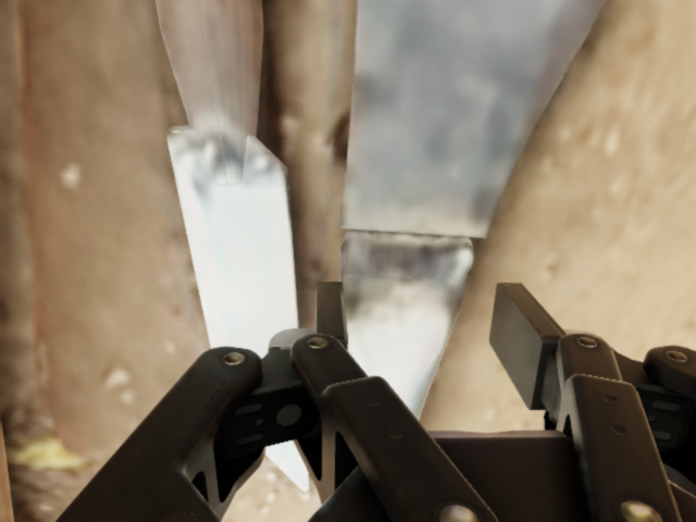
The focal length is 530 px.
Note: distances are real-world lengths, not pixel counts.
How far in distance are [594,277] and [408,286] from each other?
0.077 metres

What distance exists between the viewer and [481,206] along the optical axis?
156mm

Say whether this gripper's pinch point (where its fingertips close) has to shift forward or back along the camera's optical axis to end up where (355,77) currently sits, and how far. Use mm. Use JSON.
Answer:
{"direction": "back", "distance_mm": 37}

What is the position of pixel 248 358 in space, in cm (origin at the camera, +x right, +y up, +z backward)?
(-2.2, -2.1, -11.6)

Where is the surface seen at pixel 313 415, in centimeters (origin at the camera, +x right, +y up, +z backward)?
(-0.8, -3.6, -12.1)

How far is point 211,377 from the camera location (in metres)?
0.109

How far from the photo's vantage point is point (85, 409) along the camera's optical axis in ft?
0.694

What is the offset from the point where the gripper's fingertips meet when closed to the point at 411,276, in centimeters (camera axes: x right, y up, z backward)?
(-0.2, 1.0, 0.7)

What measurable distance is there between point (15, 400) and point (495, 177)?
195 mm

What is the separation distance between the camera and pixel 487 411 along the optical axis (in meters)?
0.233

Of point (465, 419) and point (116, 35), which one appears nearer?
point (116, 35)

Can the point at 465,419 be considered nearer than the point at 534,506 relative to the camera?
No

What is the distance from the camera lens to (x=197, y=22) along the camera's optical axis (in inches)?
4.71

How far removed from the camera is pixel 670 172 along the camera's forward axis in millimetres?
173

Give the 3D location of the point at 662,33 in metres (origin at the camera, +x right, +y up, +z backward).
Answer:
(0.088, 0.064, -0.148)

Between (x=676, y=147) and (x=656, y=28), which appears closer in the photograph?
(x=656, y=28)

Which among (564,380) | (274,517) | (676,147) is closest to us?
(564,380)

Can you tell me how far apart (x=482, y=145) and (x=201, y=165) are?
78mm

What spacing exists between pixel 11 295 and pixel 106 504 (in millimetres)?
128

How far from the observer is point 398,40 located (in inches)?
5.19

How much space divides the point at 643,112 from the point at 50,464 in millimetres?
264

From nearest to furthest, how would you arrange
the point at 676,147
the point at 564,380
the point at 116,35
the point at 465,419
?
the point at 564,380 < the point at 116,35 < the point at 676,147 < the point at 465,419

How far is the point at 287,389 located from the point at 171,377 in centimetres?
10.6

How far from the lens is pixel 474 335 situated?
206 millimetres

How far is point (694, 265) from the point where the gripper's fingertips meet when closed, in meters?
0.108

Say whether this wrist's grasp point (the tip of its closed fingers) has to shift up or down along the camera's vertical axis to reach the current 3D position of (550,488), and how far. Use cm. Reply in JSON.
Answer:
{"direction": "down", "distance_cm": 2.2}

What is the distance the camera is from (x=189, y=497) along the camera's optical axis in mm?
80
